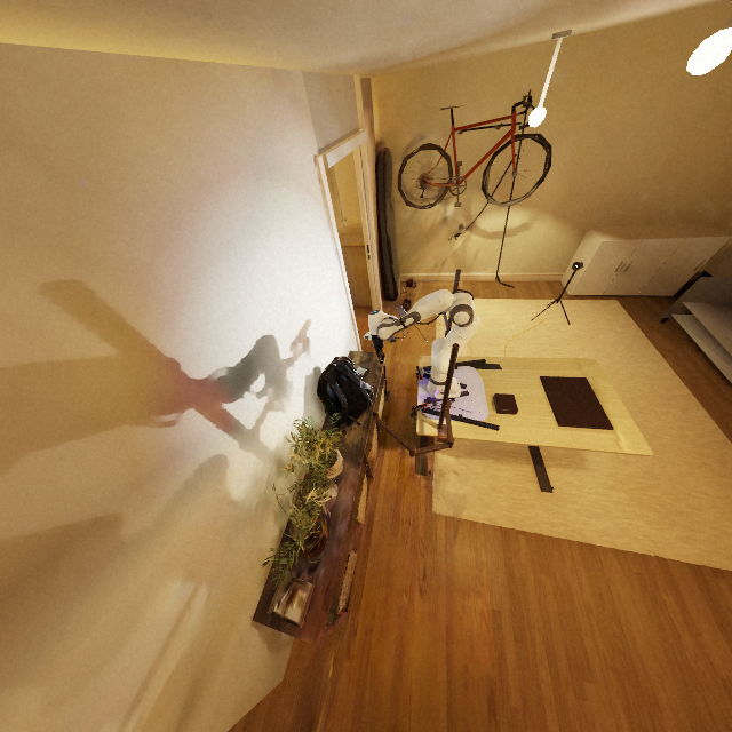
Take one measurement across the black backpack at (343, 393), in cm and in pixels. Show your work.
Actual size ≈ 33.1 cm
Edge pixels: (324, 408), (362, 381)
Size in the image = √((362 − 324)² + (408 − 381)²) = 47 px
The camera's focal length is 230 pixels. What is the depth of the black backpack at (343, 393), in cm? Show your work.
Distance from the camera = focal length × actual size / size in the image = 230 × 33.1 / 47 = 162.0 cm
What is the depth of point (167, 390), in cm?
66.3
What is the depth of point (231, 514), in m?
0.936
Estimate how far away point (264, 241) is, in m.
1.012
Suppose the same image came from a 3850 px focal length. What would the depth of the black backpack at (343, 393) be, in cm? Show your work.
Distance from the camera = focal length × actual size / size in the image = 3850 × 33.1 / 47 = 2711.4 cm
